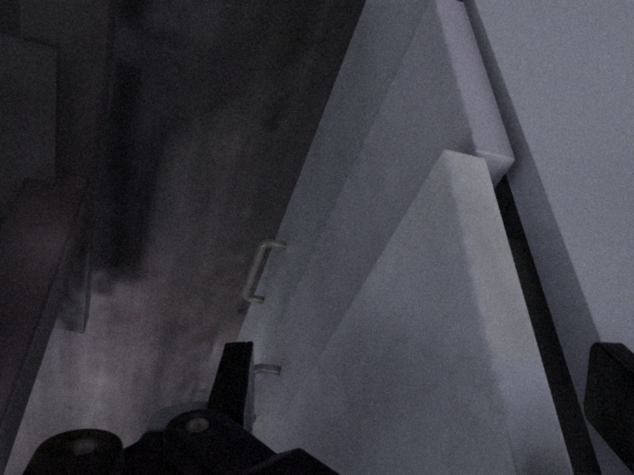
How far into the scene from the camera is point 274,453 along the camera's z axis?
10.1 centimetres

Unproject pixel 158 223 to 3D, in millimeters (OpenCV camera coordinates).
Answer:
(-219, -20, 844)

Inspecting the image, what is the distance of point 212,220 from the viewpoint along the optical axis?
841mm

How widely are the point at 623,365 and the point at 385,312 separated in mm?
132

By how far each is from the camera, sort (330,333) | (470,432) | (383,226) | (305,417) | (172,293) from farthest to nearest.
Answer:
(172,293) > (330,333) > (305,417) > (383,226) > (470,432)

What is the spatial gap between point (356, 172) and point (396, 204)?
0.308ft

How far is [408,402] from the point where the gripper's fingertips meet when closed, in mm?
64

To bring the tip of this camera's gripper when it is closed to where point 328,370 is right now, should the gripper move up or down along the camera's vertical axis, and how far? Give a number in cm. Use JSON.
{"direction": "down", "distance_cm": 4.1}

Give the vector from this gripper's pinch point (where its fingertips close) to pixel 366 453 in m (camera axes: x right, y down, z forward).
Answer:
(-0.006, 0.058, 0.087)

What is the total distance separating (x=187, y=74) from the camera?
66.2 centimetres

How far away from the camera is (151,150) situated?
74.4 centimetres

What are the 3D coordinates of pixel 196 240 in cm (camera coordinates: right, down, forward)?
(-17.2, 0.4, 87.2)

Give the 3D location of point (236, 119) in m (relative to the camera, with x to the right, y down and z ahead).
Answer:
(-0.094, -0.138, 0.709)

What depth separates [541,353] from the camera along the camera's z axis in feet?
0.693

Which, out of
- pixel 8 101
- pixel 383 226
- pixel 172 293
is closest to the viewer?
pixel 383 226

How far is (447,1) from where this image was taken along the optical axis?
1.066 feet

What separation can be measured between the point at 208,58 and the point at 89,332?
61.1 centimetres

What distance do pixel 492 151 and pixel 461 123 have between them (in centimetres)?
2.2

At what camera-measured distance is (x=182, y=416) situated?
0.111 metres

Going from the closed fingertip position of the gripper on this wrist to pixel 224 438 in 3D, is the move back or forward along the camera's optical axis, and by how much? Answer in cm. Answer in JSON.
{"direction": "back", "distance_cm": 6.5}

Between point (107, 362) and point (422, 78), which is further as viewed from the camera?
point (107, 362)

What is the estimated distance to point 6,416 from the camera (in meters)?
0.472

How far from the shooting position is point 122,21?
61.5 cm

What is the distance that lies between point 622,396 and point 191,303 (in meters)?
0.899

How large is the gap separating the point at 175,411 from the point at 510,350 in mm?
103

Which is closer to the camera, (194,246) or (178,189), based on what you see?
(178,189)
